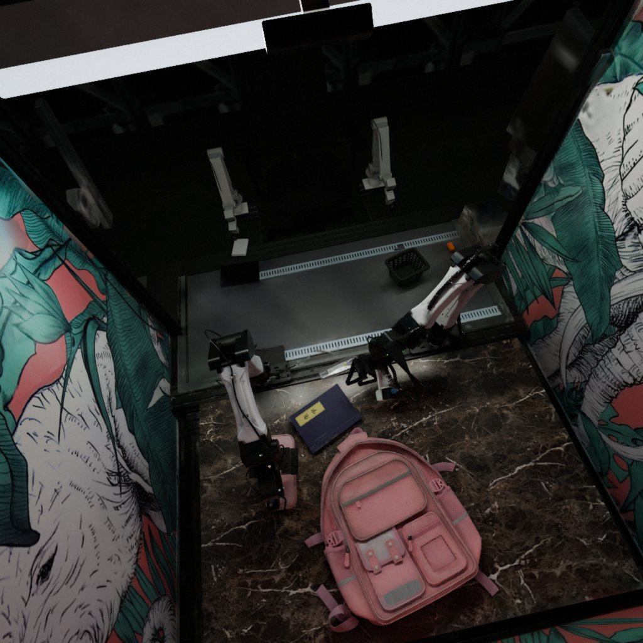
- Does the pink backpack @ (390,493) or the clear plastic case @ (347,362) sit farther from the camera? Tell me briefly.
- The more distant is the clear plastic case.
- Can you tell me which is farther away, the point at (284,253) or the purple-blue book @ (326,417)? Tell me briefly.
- The point at (284,253) is further.
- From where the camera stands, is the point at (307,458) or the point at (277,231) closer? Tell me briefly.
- The point at (307,458) is nearer.
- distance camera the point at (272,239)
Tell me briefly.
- 258.1 centimetres, roughly.
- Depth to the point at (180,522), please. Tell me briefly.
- That's 109.2 centimetres.
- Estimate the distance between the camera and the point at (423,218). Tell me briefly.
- I'd say 156.7 centimetres.
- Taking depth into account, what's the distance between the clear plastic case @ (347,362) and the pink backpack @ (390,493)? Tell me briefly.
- Around 42.0 centimetres.
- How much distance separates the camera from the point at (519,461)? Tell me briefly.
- 105.6 centimetres.
